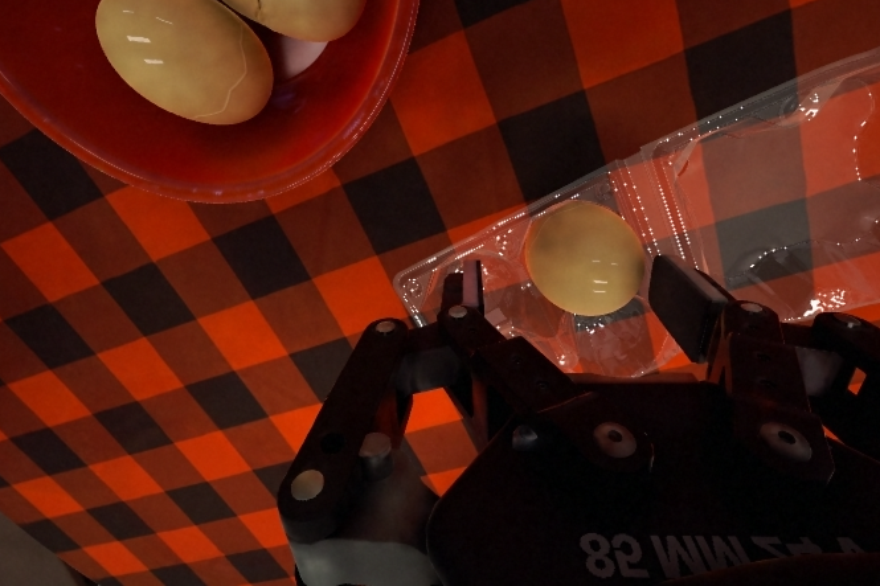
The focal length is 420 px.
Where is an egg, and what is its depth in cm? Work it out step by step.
Location: (578, 262)
Edge pixels: (559, 207), (611, 312)
Apparent size = sqrt((611 - 559)**2 + (312 - 207)**2) = 117 px
Real size ~ 4.6 cm
Depth = focal length * real size / apparent size = 420 * 4.6 / 117 = 16.5 cm
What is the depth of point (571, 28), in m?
0.175
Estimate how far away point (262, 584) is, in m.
0.368
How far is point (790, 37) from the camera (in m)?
0.171
